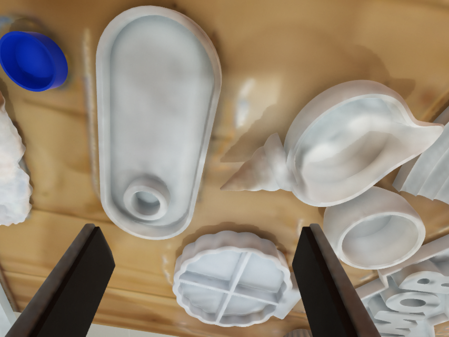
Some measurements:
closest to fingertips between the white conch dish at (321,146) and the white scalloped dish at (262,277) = the white conch dish
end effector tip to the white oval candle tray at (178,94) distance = 8.8 centimeters
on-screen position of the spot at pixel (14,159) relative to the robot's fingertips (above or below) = above
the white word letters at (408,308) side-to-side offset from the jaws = right by 17.6 centimeters
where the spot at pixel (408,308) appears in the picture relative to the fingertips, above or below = below
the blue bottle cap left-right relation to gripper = left
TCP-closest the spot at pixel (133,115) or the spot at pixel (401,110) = the spot at pixel (133,115)
